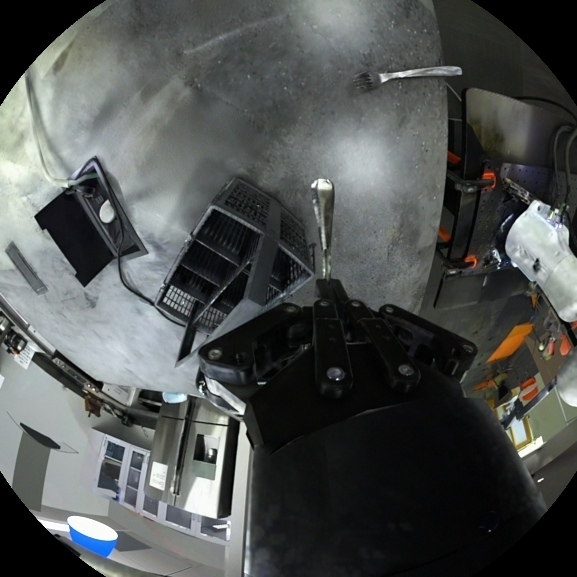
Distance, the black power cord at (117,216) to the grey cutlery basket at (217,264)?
22.6 cm.

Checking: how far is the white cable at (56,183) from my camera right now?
25.6 cm.

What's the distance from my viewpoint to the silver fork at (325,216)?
18.0 cm.

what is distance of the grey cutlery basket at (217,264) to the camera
33.5 cm.

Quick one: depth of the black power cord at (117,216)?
33.4 cm.

